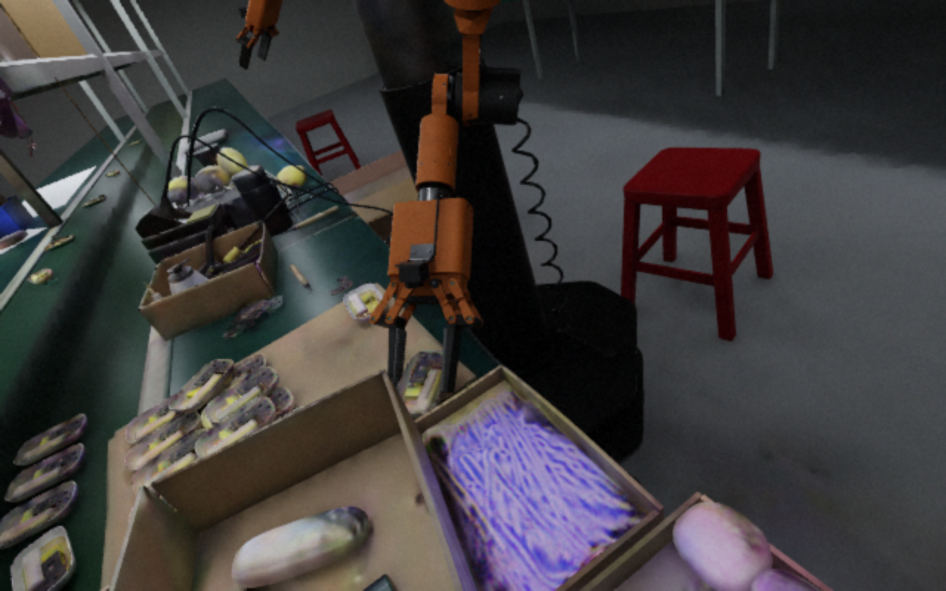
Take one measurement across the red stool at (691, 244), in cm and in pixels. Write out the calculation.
Physical size: about 45.8 cm
Edges: (622, 244), (770, 244)
Size in the image = 770 - 622 = 148 px
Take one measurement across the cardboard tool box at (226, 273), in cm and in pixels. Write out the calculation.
Physical size: about 24.7 cm
Edges: (139, 311), (277, 252)
Size in the image = sqrt((277 - 139)^2 + (311 - 252)^2) = 150 px
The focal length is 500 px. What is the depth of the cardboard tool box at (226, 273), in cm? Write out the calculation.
Distance = focal length * physical size / size in the image = 500 * 24.7 / 150 = 82.3 cm
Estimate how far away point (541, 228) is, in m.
2.294
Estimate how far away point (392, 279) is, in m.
0.531
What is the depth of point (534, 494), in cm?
35.2
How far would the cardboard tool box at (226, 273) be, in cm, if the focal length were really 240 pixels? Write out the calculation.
Distance = focal length * physical size / size in the image = 240 * 24.7 / 150 = 39.5 cm
